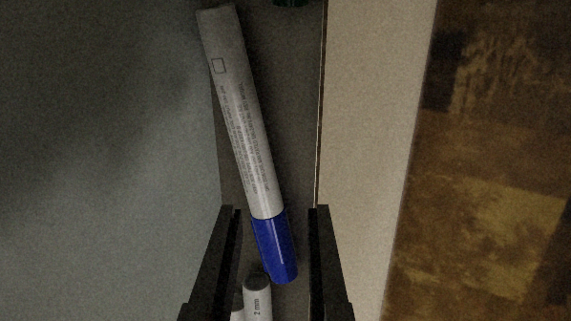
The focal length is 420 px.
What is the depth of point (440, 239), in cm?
115.4
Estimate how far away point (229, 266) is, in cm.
12.1
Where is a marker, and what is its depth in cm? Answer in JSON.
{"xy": [220, 33], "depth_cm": 16.2}
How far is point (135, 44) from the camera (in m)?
0.149
